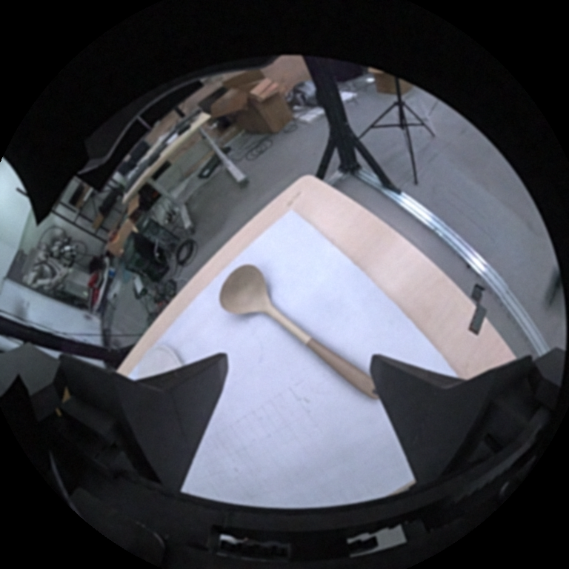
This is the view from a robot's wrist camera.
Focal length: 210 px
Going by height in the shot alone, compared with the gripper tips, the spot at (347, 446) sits lower.
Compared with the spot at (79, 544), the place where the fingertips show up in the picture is higher.
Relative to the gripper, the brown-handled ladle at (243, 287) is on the left.
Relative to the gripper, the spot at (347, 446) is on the right.
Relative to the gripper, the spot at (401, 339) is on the right.
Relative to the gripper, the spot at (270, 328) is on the left.
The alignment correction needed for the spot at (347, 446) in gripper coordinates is 7.9 centimeters right and 20.0 centimeters down.
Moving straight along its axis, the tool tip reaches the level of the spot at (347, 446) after 10.3 centimeters.
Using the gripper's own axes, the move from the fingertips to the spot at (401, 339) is 15.0 centimeters right, 5.3 centimeters down and 14.9 centimeters forward.
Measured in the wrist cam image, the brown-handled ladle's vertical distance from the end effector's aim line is 0.2 centimeters up.
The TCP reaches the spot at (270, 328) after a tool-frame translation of 3.6 centimeters left, 5.9 centimeters down and 23.0 centimeters forward.
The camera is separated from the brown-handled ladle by 37.4 centimeters.
